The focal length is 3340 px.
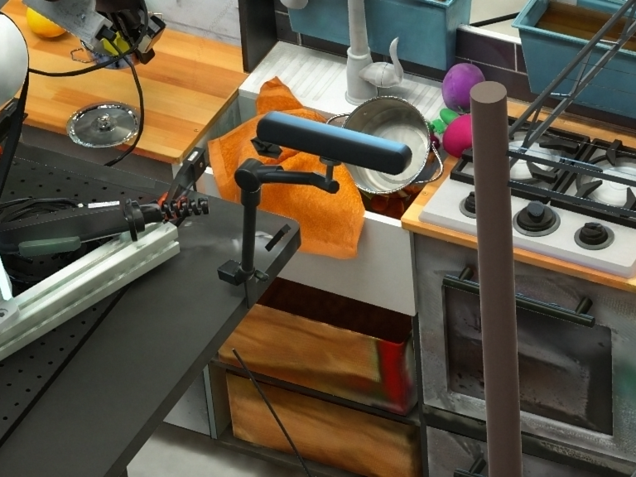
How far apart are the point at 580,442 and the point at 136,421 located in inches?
31.23

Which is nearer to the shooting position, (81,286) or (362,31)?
(81,286)

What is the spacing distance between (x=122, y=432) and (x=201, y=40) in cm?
93.8

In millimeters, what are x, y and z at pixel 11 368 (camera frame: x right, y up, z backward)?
(-355, -150, -3865)

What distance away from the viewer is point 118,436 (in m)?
3.779

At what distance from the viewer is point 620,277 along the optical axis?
13.569 ft

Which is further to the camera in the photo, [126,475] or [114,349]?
[126,475]

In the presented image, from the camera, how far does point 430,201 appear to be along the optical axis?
4254mm

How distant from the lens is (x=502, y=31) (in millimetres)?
5525

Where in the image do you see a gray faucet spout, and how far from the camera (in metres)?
[358,23], 4.369 metres

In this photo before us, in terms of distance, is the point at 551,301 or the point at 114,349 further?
the point at 551,301

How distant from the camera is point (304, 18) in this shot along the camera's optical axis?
14.655 ft

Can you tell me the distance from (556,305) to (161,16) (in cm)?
76.4

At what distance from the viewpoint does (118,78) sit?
14.854ft

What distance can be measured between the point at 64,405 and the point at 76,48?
0.887 m

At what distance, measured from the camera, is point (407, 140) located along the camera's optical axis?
4383mm

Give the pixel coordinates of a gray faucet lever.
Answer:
[378, 69]

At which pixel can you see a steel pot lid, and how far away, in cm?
(124, 122), 444.3 cm

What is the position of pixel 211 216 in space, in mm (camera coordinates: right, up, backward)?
(-130, 27, -4069)

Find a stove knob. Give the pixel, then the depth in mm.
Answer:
[526,219], 4190 mm

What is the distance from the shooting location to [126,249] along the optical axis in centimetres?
395.0
